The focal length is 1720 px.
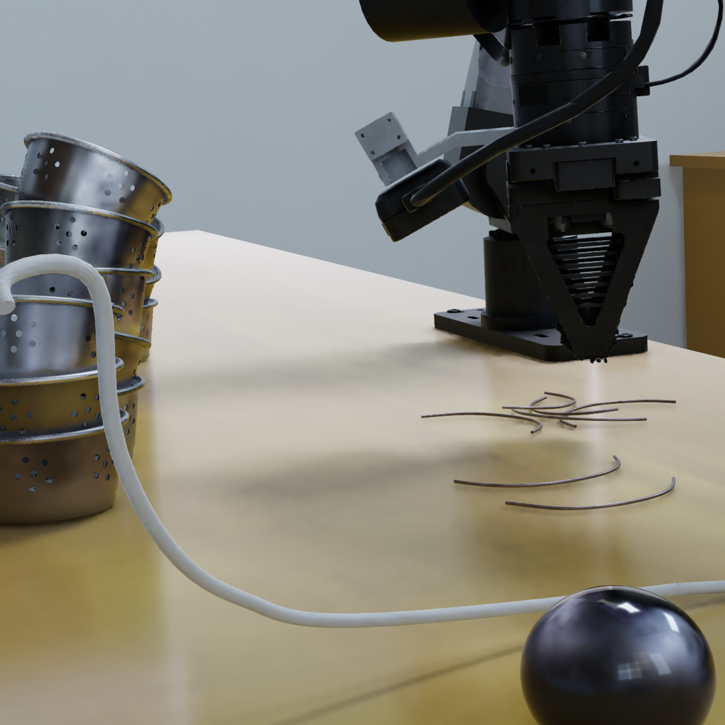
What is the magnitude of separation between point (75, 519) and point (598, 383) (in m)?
0.36

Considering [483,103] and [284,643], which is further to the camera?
[483,103]

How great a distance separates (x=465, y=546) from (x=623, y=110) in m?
0.24

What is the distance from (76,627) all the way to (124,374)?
251mm

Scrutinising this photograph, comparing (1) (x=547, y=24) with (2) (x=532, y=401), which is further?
(2) (x=532, y=401)

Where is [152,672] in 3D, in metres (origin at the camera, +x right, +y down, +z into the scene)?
(-0.063, 0.093, 0.515)

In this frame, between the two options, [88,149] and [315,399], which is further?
[315,399]

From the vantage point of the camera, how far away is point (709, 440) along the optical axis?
0.80 m

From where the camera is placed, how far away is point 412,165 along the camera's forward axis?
0.79 metres

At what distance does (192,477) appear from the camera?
779mm

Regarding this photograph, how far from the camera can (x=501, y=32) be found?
1088 mm

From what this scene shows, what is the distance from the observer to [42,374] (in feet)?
2.28

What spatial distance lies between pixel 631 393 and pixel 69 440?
0.35m

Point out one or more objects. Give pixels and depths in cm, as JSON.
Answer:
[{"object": "white charging cable", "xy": [107, 322], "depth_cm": 38.9}]

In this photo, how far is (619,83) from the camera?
0.68 m

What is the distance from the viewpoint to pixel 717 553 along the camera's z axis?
0.61 meters

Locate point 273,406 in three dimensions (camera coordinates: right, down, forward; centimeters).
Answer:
(-4.9, 2.4, 94.5)

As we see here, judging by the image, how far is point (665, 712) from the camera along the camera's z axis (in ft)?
1.35
